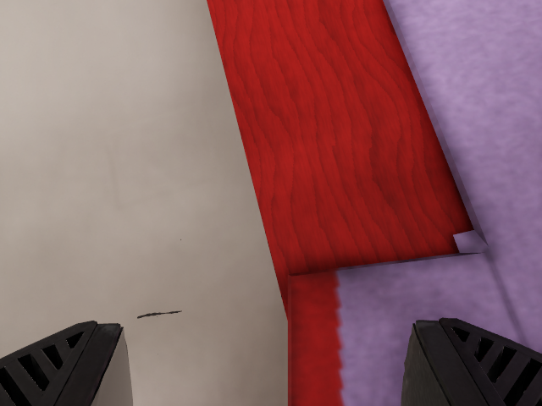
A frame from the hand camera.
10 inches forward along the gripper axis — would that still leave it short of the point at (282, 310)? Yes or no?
No

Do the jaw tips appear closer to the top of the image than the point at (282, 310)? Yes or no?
No

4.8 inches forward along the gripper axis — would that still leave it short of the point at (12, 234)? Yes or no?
Yes

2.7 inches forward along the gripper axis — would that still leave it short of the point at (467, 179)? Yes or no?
No

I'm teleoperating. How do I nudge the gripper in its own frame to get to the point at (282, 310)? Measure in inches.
0.2 right, 2.9 down, 5.0 forward

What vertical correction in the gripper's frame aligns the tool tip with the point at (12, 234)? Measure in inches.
2.1 down

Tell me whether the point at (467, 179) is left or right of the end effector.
right

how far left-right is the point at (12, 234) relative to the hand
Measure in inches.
6.0 left

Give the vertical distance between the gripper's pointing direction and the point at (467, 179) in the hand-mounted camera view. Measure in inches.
0.8 up

